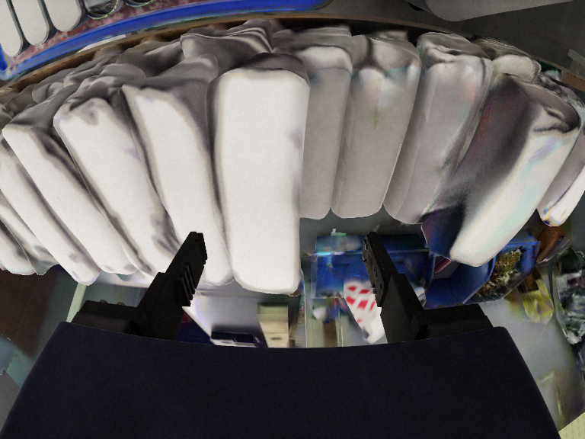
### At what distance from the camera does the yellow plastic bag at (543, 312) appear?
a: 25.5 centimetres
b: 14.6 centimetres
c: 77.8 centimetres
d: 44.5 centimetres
d

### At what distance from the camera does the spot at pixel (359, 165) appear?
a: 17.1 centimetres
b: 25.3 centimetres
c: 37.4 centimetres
b

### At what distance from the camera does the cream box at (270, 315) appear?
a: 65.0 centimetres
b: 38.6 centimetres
a

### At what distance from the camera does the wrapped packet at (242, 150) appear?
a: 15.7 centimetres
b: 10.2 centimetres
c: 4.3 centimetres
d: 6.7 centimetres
a

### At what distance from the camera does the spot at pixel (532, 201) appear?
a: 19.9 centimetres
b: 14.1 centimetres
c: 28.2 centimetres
a

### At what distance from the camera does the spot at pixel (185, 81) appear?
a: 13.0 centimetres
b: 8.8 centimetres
a

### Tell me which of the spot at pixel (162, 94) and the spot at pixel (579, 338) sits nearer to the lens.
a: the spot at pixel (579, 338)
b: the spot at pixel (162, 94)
b

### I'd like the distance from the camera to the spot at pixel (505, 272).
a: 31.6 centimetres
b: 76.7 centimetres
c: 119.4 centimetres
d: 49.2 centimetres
d

